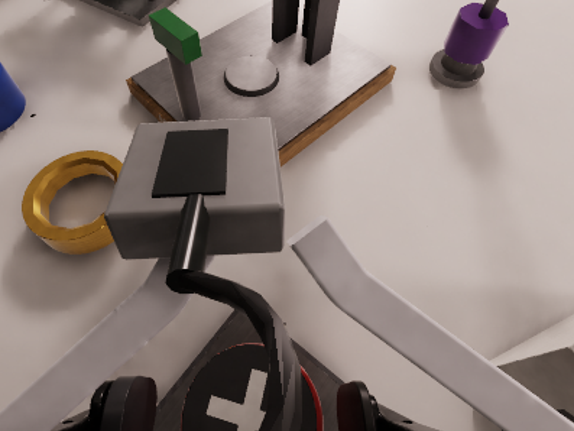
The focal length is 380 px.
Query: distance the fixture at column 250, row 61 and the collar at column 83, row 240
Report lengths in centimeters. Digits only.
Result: 19.4
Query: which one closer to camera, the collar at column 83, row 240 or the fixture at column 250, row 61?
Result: collar
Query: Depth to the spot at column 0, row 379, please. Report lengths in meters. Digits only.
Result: 0.217
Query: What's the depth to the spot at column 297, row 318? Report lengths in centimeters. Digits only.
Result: 24.4
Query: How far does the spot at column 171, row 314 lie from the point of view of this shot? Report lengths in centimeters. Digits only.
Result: 7.7
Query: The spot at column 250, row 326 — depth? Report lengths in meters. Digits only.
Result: 0.231
